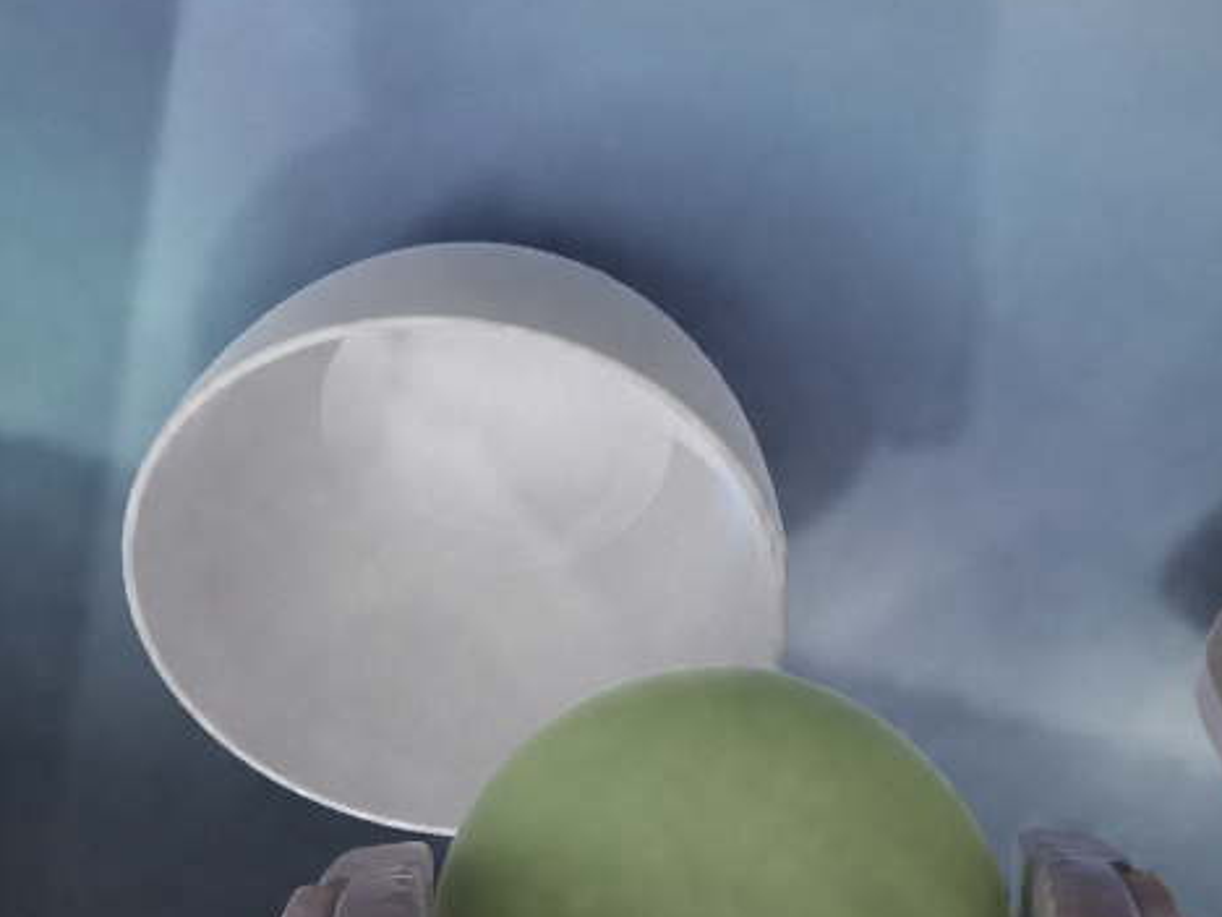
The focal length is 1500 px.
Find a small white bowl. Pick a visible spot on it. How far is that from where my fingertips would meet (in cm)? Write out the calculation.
Where the fingertips would meet: pixel (716, 883), depth ~ 20.1 cm
Small white bowl: pixel (505, 536), depth ~ 29.3 cm
Ahead = object depth - fingertip depth = 29.3 - 20.1 = 9.2 cm
Right of the fingertips ~ -3.8 cm
Down from the fingertips ~ -3.4 cm
Distance = sqrt(ahead**2 + right**2 + down**2) = sqrt(9.2**2 + (-3.8)**2 + (-3.4)**2) = 10.5 cm
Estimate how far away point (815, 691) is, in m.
0.188
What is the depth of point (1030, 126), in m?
0.251
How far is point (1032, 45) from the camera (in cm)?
24.4
